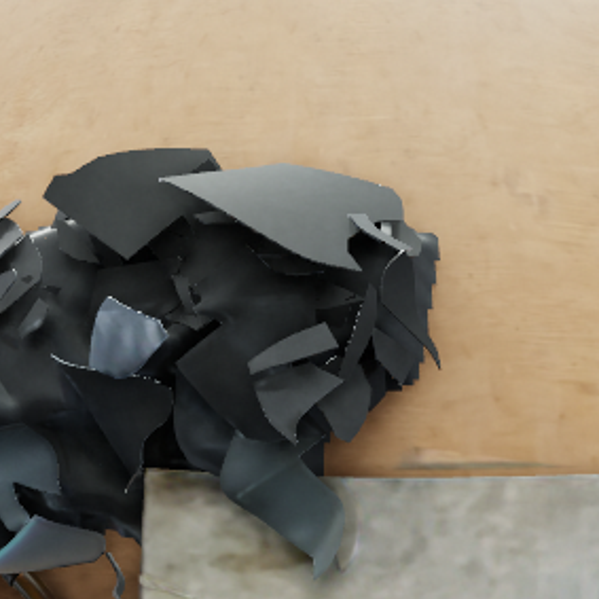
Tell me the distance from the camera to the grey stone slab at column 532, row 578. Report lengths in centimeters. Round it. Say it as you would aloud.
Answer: twenty-two centimetres
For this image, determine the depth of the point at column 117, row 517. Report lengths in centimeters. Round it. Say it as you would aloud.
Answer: twenty-five centimetres
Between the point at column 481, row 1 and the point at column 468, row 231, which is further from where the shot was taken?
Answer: the point at column 481, row 1
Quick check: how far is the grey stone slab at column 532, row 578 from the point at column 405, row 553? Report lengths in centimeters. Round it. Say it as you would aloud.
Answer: six centimetres
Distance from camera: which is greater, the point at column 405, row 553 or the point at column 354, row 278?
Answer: the point at column 354, row 278
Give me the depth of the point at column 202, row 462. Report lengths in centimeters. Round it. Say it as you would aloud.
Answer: twenty-five centimetres
